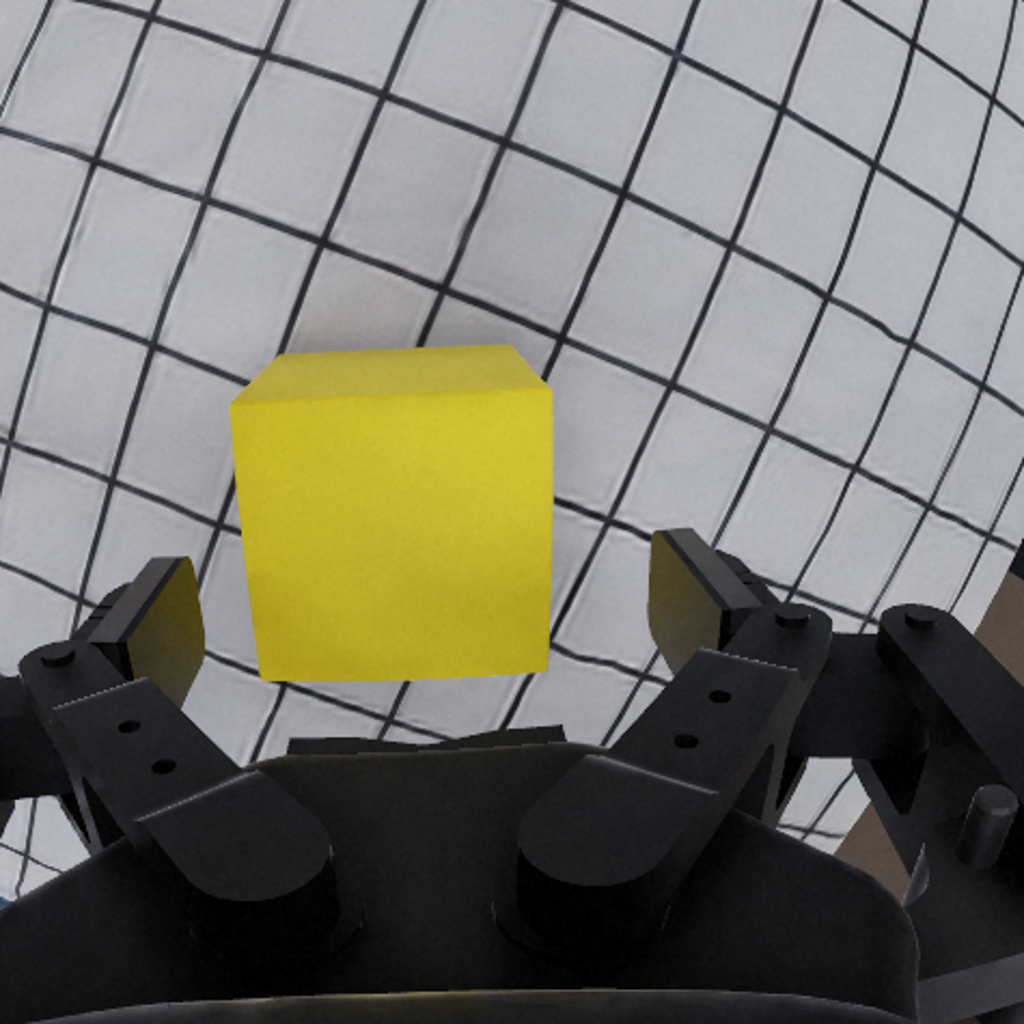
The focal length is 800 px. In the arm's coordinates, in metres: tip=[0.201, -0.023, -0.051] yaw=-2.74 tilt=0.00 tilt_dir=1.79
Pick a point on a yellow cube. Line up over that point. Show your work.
Yellow cube: pixel (451, 563)
Spot straight below the gripper: (422, 531)
Error right in the image ≈ 0.006 m
Error up in the image ≈ -0.008 m
Image right, in the arm's axes = (cos(yaw), sin(yaw)) = (cos(-2.74), sin(-2.74)) = (-0.920, -0.391)
Image up, in the arm's axes = (-sin(yaw), cos(yaw)) = (0.391, -0.920)
Move = error right · image right + error up · image up = 0.006 · (-0.920, -0.391) + (-0.008) · (0.391, -0.920) = (-0.009, 0.005) m
New position = tip + move = (0.201, -0.023) + (-0.009, 0.005) = (0.192, -0.018) m
Length of the move = √((-0.009)² + 0.005²) = 0.010 m
Lined up before the move (within 0.02 m)? 0.010 < 0.02, so yes
